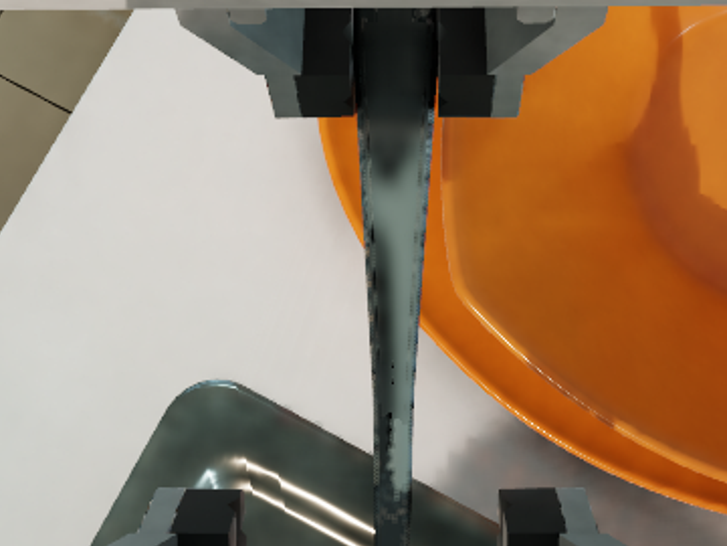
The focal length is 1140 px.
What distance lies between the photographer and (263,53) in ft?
0.606

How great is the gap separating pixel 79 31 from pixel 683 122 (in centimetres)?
100.9

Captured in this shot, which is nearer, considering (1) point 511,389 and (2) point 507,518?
(2) point 507,518

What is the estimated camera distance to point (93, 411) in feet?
1.112

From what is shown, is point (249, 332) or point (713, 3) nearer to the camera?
point (713, 3)

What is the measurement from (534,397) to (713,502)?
0.182ft

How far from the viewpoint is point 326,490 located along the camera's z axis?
33.0 centimetres

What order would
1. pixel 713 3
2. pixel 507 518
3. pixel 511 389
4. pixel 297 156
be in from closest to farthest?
pixel 713 3, pixel 507 518, pixel 511 389, pixel 297 156

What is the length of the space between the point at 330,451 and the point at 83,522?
73mm

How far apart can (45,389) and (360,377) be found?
0.092 metres

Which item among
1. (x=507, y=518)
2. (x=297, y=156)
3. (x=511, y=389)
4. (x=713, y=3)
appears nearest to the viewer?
(x=713, y=3)

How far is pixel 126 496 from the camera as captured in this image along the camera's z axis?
0.333m

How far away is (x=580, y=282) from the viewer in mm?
294

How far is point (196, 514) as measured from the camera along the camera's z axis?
0.188 meters

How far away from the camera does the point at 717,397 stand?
286 millimetres

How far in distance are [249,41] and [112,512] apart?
0.192 meters

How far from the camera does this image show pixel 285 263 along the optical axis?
0.342 metres

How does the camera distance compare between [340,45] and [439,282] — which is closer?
[340,45]

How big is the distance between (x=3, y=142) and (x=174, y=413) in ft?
3.143

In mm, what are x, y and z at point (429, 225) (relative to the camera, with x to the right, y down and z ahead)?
(19, -14, 329)

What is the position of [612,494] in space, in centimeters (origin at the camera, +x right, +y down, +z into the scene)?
(7.1, 6.3, 32.9)

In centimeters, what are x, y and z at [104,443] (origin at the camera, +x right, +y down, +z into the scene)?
(-7.5, 4.9, 33.8)

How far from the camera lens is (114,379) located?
340 millimetres
